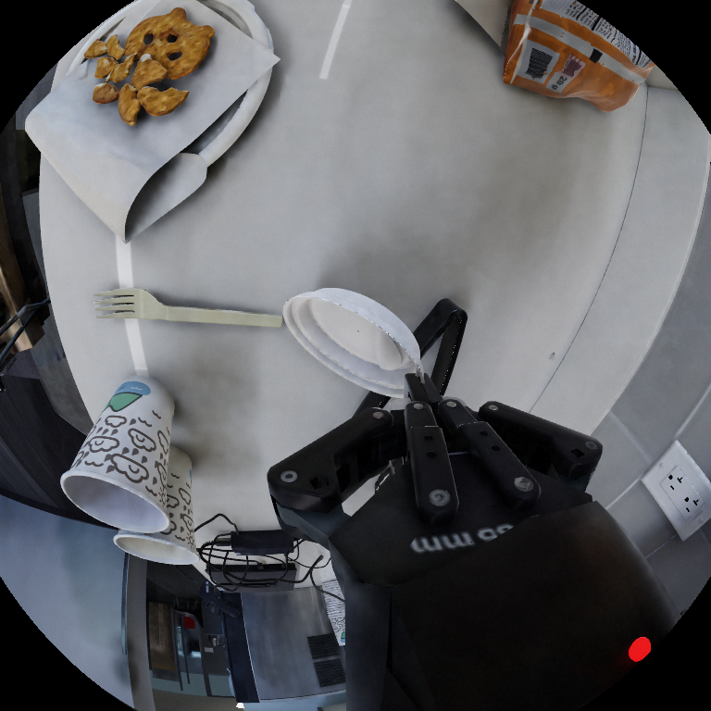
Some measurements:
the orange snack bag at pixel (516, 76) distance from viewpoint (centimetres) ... 12.0
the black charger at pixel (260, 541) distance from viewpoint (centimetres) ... 39.7
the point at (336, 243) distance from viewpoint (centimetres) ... 18.9
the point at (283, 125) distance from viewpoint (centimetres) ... 13.4
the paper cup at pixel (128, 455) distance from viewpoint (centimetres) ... 13.9
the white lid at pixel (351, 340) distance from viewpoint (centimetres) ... 19.0
